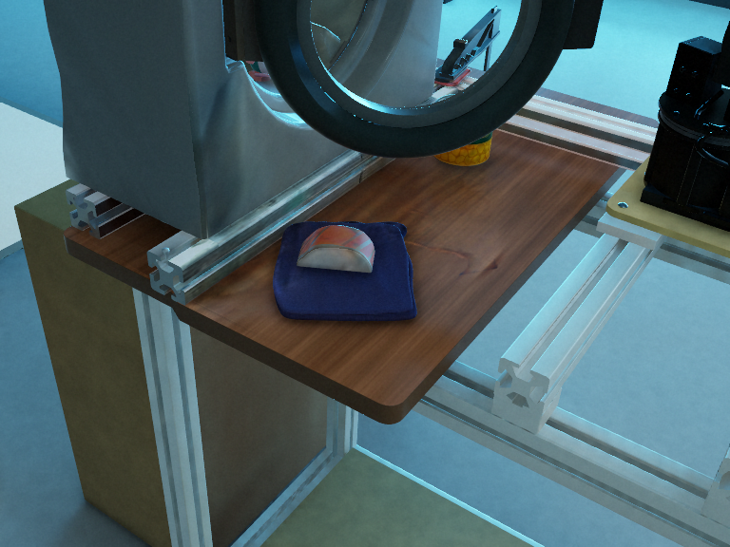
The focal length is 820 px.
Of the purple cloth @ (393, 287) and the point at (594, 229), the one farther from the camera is the point at (594, 229).
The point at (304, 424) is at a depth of 141.4 centimetres.
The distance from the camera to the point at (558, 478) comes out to 60.2 centimetres.
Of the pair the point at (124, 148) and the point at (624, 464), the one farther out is the point at (124, 148).
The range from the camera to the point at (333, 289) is 67.3 centimetres.
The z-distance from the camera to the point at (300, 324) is 65.5 centimetres.
